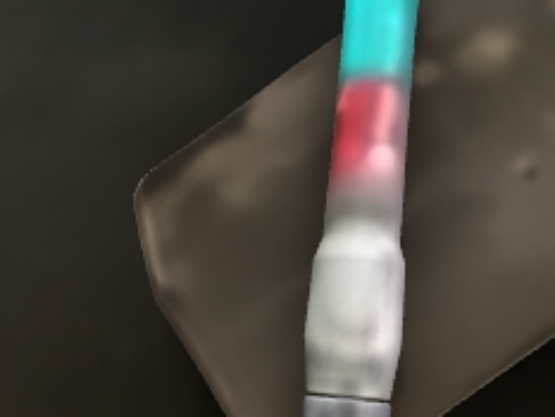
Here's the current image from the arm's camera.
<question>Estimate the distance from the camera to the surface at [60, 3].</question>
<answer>Looks like 10.9in.</answer>
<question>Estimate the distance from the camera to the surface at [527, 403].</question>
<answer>Looks like 10.0in.</answer>
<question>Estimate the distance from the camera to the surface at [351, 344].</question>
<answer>Looks like 6.8in.</answer>
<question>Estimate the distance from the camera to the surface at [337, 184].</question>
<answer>Looks like 7.2in.</answer>
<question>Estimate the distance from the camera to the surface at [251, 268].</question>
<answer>Looks like 7.6in.</answer>
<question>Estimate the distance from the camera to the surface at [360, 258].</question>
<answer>Looks like 6.9in.</answer>
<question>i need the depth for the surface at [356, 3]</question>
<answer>7.4in or so.</answer>
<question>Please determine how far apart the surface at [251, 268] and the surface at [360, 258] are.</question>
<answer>That's roughly 1.0in.</answer>
